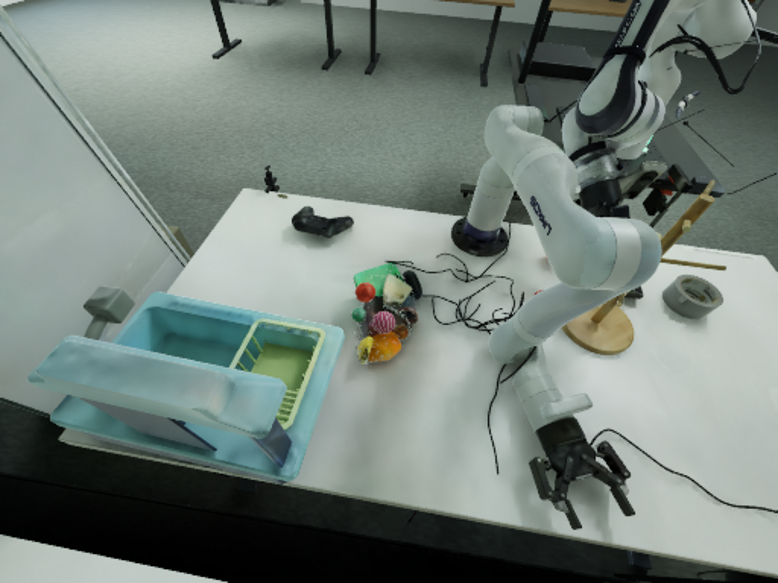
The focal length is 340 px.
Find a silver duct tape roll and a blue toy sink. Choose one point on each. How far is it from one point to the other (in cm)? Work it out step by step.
Silver duct tape roll: pixel (672, 296), depth ~ 81.7 cm
Blue toy sink: pixel (149, 401), depth ~ 30.1 cm
Difference across the image ~ 90.5 cm
Depth difference = 81.7 - 30.1 = 51.6 cm
Straight-line distance = sqrt(difference across the image**2 + depth difference**2) = sqrt(90.5**2 + 51.6**2) = 104.2 cm
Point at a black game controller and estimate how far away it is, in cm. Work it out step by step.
Position in the image: (307, 217)
Edge pixels: (293, 216), (346, 229)
Span in the image = sqrt((346 - 293)**2 + (229 - 216)**2) = 55 px
Actual span ~ 14.5 cm
Distance = focal length * actual span / span in the image = 340 * 14.5 / 55 = 89.6 cm
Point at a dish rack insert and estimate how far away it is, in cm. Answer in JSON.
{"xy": [274, 365], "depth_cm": 63.1}
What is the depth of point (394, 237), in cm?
94.8
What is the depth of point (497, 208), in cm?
83.1
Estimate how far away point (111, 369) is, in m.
0.31
